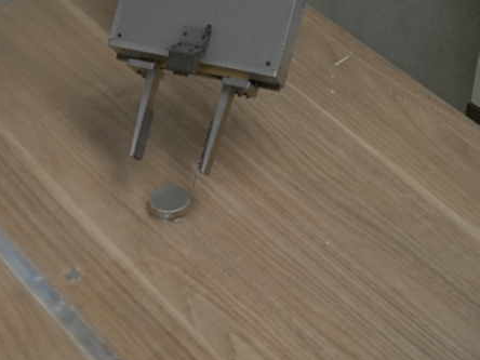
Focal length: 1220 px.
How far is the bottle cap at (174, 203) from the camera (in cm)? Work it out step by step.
Actual size ≈ 3.7 cm
Endpoints: (150, 203), (190, 203)
Apparent size = 190 − 150 = 40 px
Distance = focal length × actual size / apparent size = 1220 × 3.7 / 40 = 112.8 cm
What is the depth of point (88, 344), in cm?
104.7
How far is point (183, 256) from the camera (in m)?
1.116
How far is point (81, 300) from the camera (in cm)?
108.4
